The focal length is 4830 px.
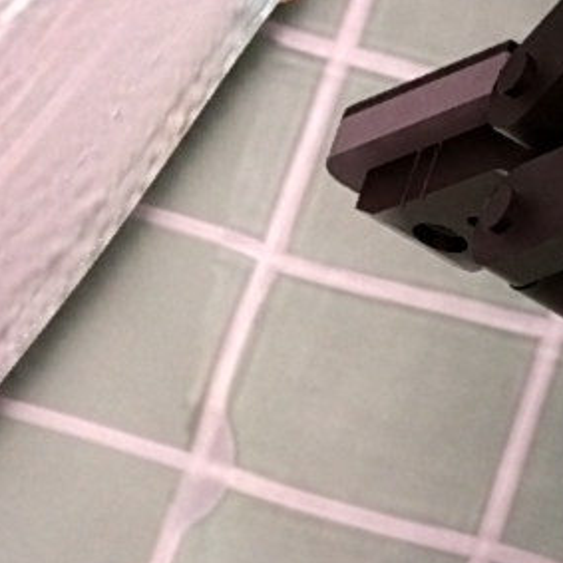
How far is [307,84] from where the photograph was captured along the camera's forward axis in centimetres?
77.8

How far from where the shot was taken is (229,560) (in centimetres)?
74.3

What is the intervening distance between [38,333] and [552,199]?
0.861 feet

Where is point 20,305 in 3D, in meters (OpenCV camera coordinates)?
(-0.039, 0.004, 0.728)

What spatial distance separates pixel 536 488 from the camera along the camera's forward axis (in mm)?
746

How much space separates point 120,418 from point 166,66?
0.184 ft

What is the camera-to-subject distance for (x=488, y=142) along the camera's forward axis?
515 mm

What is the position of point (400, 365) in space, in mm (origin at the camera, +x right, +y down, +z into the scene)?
(19, 13, 757)

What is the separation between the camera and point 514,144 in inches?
20.05

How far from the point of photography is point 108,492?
748 millimetres

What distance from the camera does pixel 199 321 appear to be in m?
0.76

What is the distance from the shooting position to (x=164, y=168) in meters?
0.77

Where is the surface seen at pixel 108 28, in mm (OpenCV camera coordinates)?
(-26, -39, 736)

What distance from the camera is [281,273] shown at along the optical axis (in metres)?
0.76
